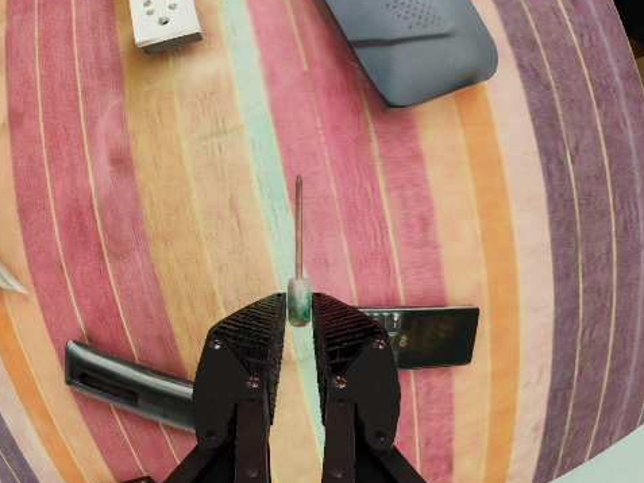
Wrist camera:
### So how far away from us is the white wall socket at pixel <153, 12> in this picture? Roughly is fine.
Approx. 0.20 m

### How far is the small screwdriver at pixel <297, 288> from me, looking through this camera? Roughly is fine.
Approx. 0.17 m

### What's the depth of the black remote at pixel <83, 363> in this frame? Roughly is fine.
Approx. 0.23 m

